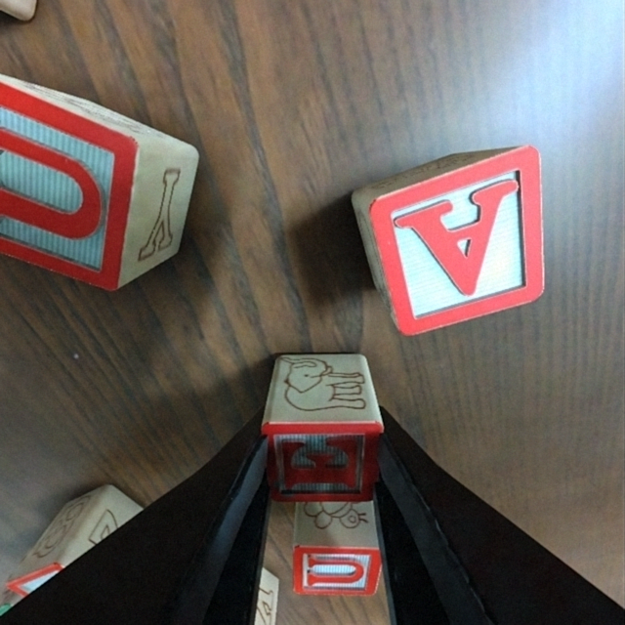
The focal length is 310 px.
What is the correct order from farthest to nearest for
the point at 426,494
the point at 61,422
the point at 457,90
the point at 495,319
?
the point at 61,422 → the point at 495,319 → the point at 457,90 → the point at 426,494

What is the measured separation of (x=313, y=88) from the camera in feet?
0.239

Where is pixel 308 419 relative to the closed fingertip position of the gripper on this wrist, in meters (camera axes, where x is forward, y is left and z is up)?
(-0.023, 0.004, 0.008)

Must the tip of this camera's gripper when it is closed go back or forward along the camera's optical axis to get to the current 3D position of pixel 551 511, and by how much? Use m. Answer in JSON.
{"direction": "forward", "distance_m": 0.041}

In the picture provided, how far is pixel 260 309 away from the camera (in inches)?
3.84

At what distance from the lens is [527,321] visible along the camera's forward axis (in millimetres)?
98

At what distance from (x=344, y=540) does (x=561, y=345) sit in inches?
3.83

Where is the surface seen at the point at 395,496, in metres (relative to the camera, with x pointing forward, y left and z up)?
(0.062, -0.017, -0.037)

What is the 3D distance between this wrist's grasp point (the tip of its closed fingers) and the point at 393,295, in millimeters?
53

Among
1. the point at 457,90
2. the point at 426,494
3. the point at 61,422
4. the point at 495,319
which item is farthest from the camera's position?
the point at 61,422

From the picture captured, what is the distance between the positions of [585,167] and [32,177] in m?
0.124

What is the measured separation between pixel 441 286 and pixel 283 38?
6.6 centimetres

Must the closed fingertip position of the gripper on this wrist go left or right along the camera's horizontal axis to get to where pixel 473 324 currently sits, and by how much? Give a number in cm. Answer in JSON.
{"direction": "right", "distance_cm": 4.9}

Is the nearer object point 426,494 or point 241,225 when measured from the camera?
point 426,494

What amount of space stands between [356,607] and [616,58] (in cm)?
25.8

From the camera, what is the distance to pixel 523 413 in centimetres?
11.5

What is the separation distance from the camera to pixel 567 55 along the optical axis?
0.229 ft

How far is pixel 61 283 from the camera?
9.5cm

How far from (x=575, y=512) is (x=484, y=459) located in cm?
5.9

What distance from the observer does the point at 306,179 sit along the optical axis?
81mm

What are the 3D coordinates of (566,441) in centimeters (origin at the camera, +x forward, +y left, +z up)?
(12.1, -10.0, -5.1)

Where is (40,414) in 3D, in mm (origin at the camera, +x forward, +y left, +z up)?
(118, 104, -39)

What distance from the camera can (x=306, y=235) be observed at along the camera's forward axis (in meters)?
0.088

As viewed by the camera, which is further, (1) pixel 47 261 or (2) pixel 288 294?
(2) pixel 288 294

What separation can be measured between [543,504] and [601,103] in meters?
0.154

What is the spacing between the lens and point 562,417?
0.378 feet
